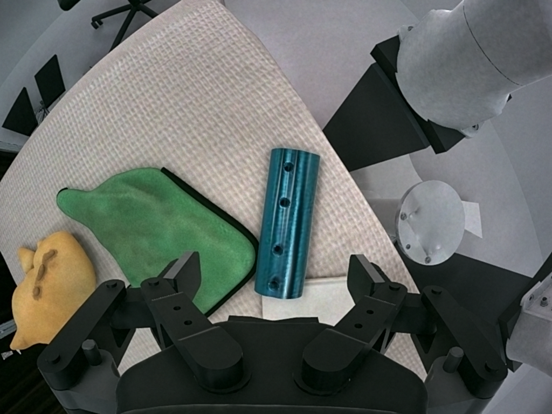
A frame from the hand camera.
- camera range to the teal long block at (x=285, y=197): 29.6 centimeters
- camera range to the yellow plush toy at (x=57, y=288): 25.2 centimeters
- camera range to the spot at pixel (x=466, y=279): 51.4 centimeters
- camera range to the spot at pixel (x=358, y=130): 49.9 centimeters
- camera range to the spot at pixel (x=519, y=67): 13.7 centimeters
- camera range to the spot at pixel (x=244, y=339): 7.3 centimeters
